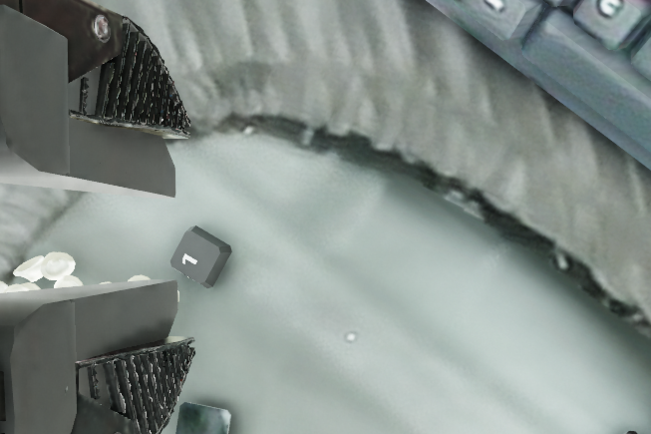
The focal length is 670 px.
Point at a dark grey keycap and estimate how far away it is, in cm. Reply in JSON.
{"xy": [207, 260], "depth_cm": 21.8}
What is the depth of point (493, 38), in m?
0.201
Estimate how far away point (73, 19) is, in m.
0.131
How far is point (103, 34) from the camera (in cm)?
14.0
